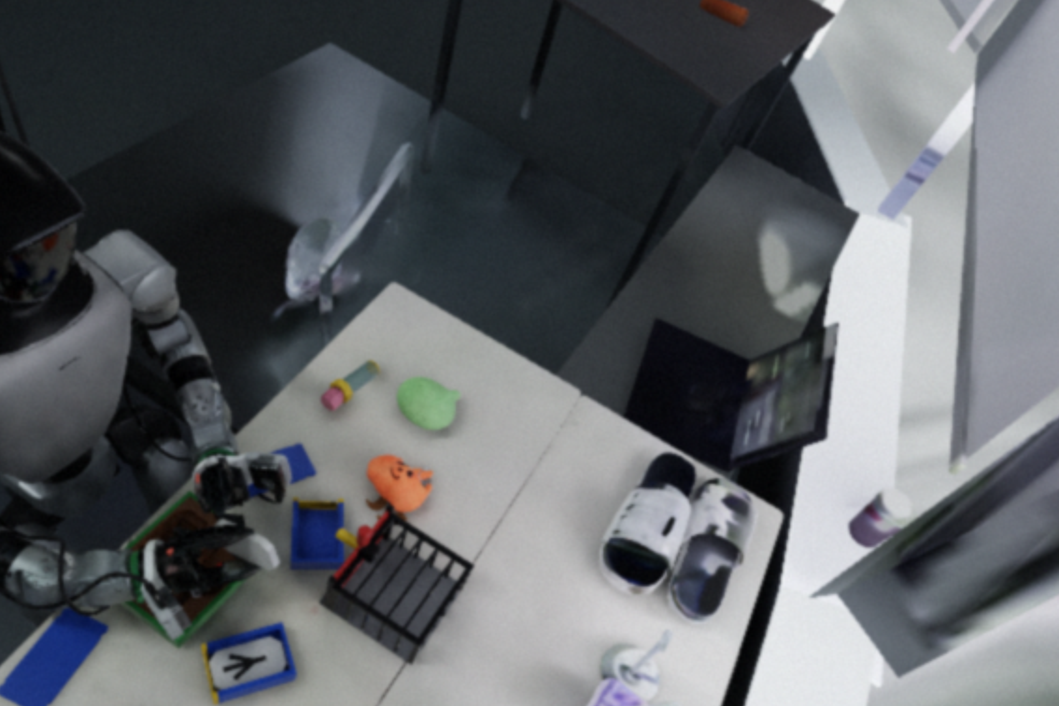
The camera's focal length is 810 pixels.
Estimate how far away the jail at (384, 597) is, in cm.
106.6
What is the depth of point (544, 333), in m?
2.64
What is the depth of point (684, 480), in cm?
131.3
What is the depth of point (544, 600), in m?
1.16
